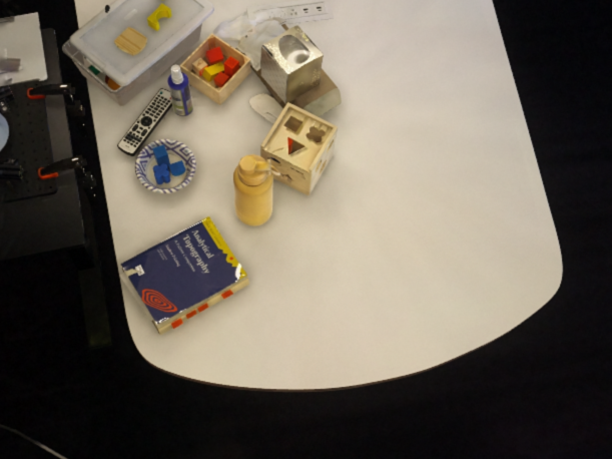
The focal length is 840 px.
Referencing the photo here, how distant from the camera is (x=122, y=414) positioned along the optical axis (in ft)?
8.65

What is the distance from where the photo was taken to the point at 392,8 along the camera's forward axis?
2.36 metres

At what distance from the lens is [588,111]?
3139mm

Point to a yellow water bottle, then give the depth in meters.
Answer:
(260, 198), 1.941 meters

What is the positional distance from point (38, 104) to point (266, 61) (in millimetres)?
558

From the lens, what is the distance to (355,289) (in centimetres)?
203.7

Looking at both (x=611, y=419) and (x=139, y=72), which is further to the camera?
(x=611, y=419)

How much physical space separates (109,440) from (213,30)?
4.191ft

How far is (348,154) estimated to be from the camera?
7.134 ft

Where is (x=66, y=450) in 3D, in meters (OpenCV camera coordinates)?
(-0.727, 0.671, 2.588)

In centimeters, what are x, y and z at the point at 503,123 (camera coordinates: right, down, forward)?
(52.8, -28.3, 223.3)

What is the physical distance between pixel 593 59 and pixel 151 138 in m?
1.90

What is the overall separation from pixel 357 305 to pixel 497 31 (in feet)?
2.98

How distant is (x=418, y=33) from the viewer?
233.0 centimetres

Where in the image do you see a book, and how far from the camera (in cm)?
[170, 278], 196.8 cm

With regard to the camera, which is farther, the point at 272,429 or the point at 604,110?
the point at 604,110

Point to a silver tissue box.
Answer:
(280, 64)

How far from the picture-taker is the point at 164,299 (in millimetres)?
1941

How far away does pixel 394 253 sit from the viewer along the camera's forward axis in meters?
2.08

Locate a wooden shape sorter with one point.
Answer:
(303, 158)

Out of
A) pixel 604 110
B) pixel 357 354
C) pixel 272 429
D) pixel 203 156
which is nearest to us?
pixel 357 354
